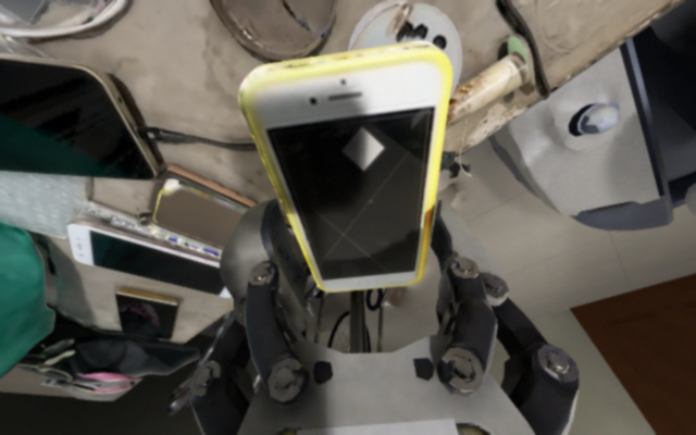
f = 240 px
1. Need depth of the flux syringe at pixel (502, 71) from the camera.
Around 12.8 cm.
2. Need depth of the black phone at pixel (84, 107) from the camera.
Around 13.6 cm.
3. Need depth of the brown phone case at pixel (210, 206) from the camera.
Around 20.0 cm.
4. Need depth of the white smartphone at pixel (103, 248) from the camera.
Around 22.6 cm.
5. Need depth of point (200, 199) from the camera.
Around 19.5 cm.
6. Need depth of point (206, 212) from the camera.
Around 20.5 cm.
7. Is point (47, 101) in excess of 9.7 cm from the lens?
Yes.
